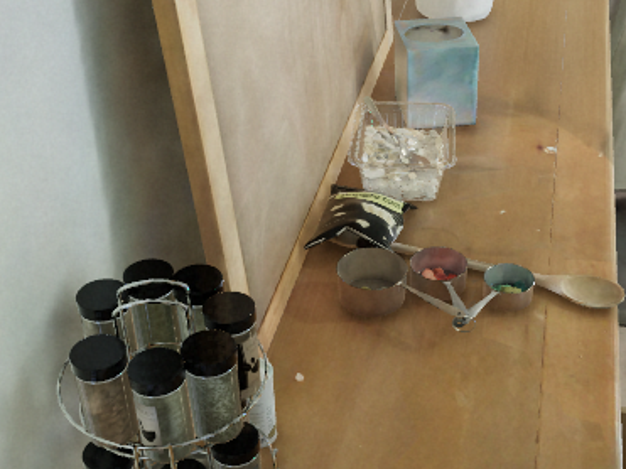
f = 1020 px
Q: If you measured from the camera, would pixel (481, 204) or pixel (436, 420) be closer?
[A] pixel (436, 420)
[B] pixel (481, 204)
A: [A]
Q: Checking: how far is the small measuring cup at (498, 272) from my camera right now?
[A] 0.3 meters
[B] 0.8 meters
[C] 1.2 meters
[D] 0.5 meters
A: [C]
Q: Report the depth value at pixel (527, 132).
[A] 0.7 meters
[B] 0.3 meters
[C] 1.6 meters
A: [C]
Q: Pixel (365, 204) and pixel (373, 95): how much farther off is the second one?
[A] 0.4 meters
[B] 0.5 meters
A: [A]
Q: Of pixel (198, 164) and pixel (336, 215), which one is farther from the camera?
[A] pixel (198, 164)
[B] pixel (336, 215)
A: [B]
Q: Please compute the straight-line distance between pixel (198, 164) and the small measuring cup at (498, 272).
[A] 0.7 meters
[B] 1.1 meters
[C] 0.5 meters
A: [C]
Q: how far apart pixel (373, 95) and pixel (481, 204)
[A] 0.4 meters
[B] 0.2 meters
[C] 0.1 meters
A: [A]
